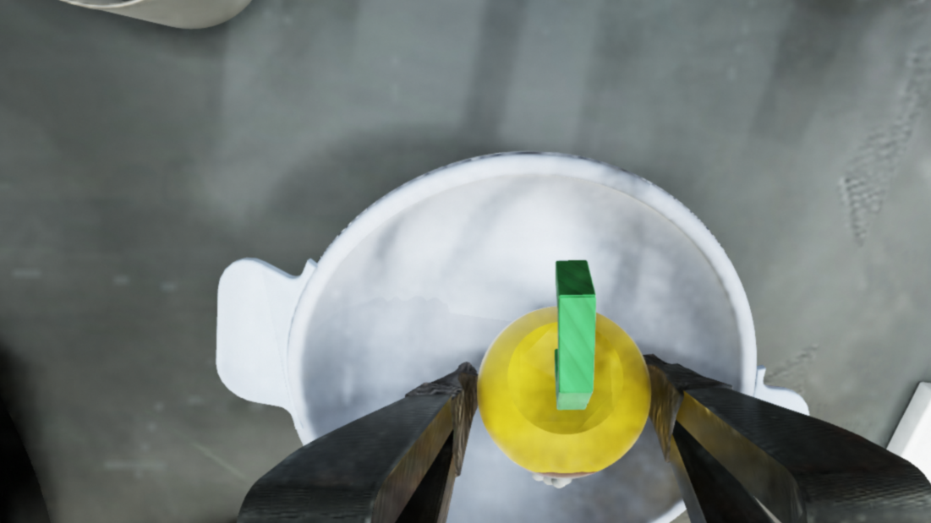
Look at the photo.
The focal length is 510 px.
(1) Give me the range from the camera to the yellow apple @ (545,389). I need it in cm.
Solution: 12.7 centimetres.
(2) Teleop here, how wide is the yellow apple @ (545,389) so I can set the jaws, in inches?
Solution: 1.7 inches.
